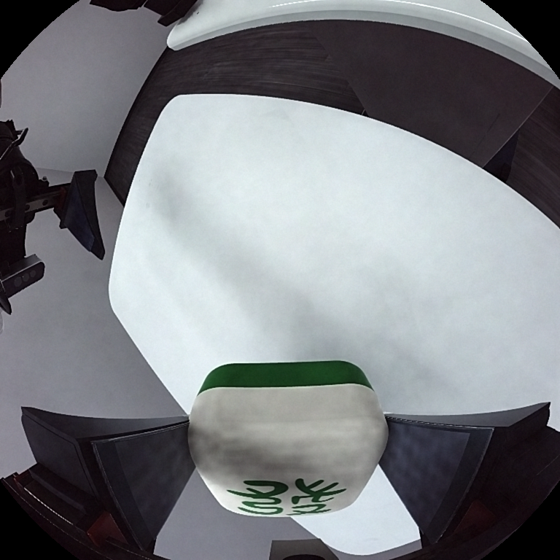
Camera distance of pixel (363,431)?

68 millimetres.

Say how far pixel (268,249) is from pixel (363,431).

174 millimetres.

Work out how far pixel (523,375) is from the camera's viewpoint.

103 millimetres.

Give the depth of pixel (264,418) relative to the camera.

74 millimetres.

What's the distance between pixel (321,71) and pixel (380,105)?

745 millimetres.

Where along the depth axis is pixel (473,269), counting from the camera?

129 millimetres.

Report the point-to-point distance between pixel (264,418) and pixel (523,375).

197 millimetres.

Depth estimate for pixel (380,105), please.

392 millimetres.

